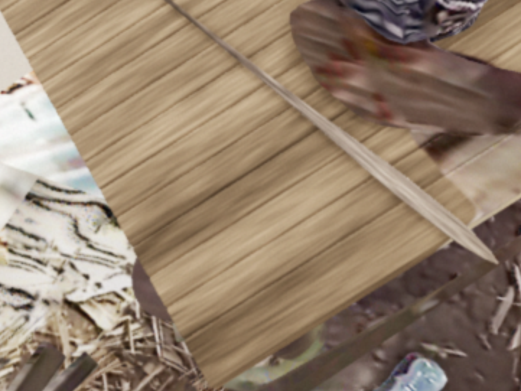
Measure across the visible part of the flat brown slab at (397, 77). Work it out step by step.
Real span ≈ 27.0 cm
Endpoints: (291, 35), (515, 124)
Apparent span = sqrt((515 - 291)^2 + (124 - 35)^2) = 241 px
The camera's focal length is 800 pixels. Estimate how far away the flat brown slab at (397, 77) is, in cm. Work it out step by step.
Depth = focal length * real span / apparent span = 800 * 27.0 / 241 = 89.6 cm
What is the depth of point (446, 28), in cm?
87.5
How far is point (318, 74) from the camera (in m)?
0.91
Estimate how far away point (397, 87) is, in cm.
88.5
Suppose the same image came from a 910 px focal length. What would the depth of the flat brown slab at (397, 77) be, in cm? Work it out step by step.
Depth = focal length * real span / apparent span = 910 * 27.0 / 241 = 102.0 cm
